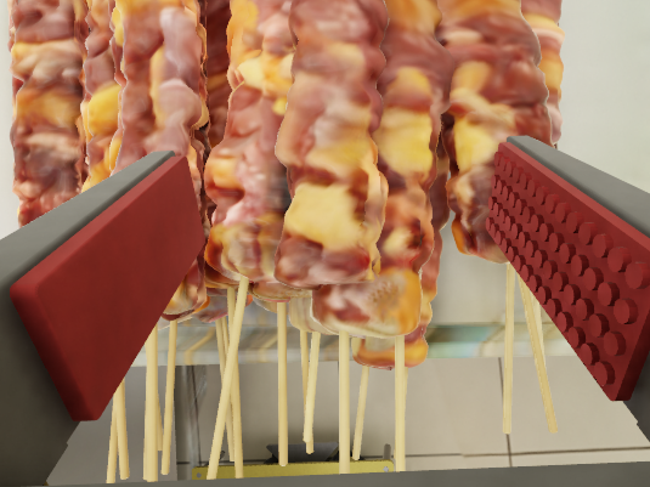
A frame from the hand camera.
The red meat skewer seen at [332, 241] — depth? 7.1 inches
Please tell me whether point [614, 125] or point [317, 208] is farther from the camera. point [614, 125]
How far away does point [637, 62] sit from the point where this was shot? 10.9 inches
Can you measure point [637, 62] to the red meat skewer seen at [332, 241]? 9.8 inches
